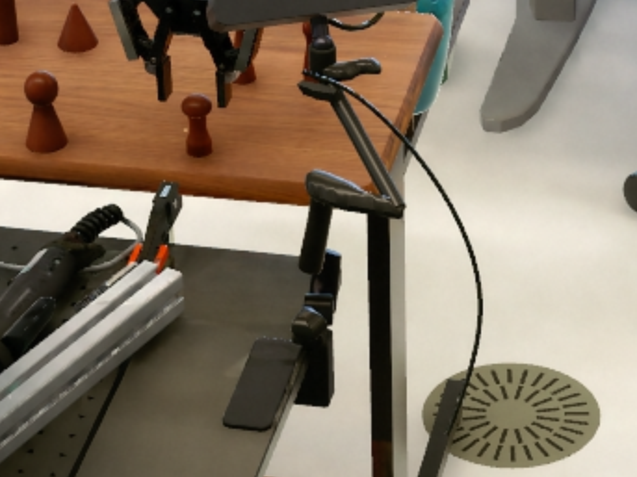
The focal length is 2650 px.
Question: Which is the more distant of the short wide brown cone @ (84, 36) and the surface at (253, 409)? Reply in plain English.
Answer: In this photo, of the short wide brown cone @ (84, 36) and the surface at (253, 409), the more distant one is the short wide brown cone @ (84, 36).

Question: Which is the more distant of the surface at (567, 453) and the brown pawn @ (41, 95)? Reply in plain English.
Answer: In this photo, of the surface at (567, 453) and the brown pawn @ (41, 95), the more distant one is the surface at (567, 453).

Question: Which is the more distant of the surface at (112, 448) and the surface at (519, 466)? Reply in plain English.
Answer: In this photo, of the surface at (112, 448) and the surface at (519, 466), the more distant one is the surface at (519, 466).

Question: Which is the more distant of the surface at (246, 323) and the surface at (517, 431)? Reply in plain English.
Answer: In this photo, of the surface at (246, 323) and the surface at (517, 431), the more distant one is the surface at (517, 431).

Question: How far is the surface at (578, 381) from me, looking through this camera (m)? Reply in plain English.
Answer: From the look of it, the surface at (578, 381) is 3.36 m from the camera.

